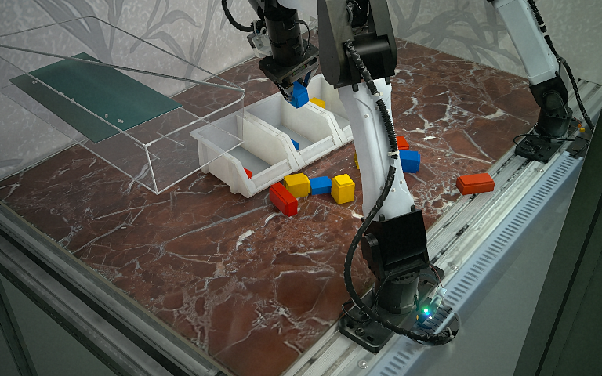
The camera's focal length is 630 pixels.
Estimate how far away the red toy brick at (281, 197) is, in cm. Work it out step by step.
Physical span ≈ 7.1 cm
Edge pixels: (270, 186), (297, 213)
Span in the image = √((297 - 270)² + (213 - 186)²) = 38 px
Distance = focal length × physical span / span in the image = 630 × 7.1 / 38 = 117.7 cm
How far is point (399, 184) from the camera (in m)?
0.884
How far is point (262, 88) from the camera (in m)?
1.515
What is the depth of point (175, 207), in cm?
114.9
